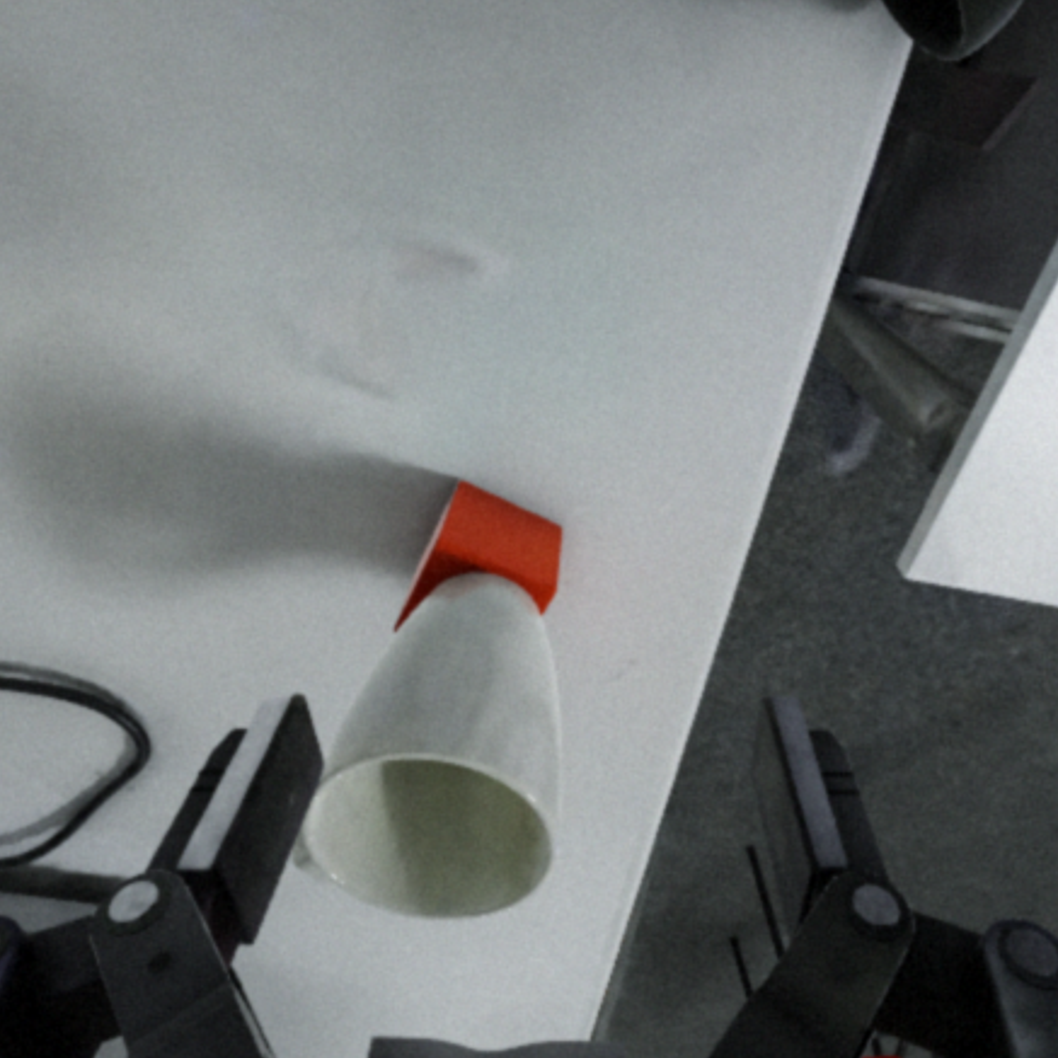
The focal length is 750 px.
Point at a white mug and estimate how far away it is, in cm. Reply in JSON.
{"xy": [417, 843], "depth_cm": 24.0}
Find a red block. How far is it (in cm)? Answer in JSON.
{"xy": [502, 545], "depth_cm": 28.8}
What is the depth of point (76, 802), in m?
0.43
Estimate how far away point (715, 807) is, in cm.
174.5
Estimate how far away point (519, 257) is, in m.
0.27
